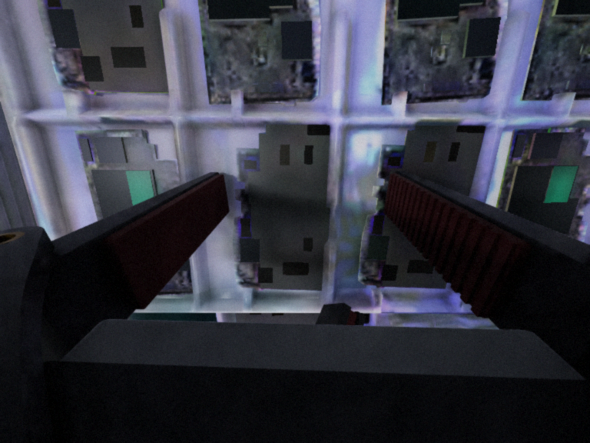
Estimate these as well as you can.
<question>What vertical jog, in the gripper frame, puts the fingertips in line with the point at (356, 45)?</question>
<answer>Up by 67 millimetres</answer>
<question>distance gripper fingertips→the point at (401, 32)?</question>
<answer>84 millimetres</answer>
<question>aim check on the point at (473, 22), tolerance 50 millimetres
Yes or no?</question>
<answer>No</answer>
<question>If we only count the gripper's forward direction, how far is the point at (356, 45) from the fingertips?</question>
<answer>5 millimetres</answer>
